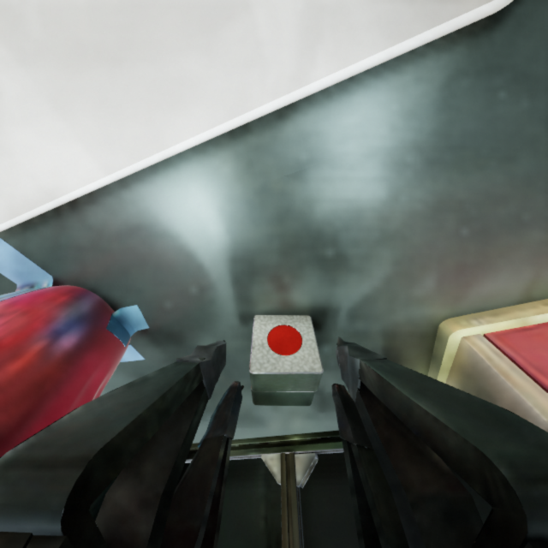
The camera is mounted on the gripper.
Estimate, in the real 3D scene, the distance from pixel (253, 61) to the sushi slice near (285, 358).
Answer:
4.5 inches
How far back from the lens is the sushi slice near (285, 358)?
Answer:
3.7 inches
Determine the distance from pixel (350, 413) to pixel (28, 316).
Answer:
6.6 inches
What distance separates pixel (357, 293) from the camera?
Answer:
4.3 inches
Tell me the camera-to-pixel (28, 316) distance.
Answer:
3.2 inches
